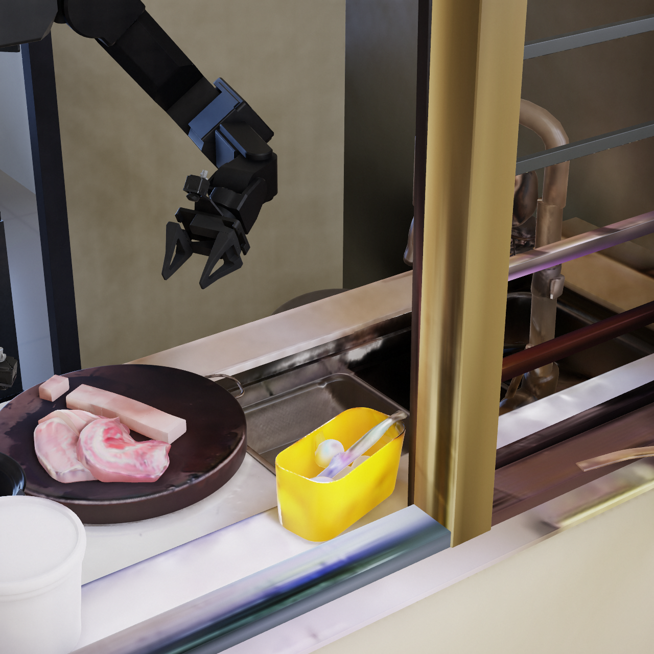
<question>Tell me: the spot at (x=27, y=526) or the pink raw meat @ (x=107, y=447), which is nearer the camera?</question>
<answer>The spot at (x=27, y=526).</answer>
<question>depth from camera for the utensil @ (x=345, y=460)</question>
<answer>Approx. 1.39 m.</answer>
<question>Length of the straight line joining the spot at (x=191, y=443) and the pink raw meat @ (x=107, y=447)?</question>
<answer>Approx. 0.12 m.</answer>
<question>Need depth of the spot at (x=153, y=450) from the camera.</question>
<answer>Approx. 1.68 m.</answer>
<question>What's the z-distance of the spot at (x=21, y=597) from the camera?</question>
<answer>Approx. 1.15 m.</answer>
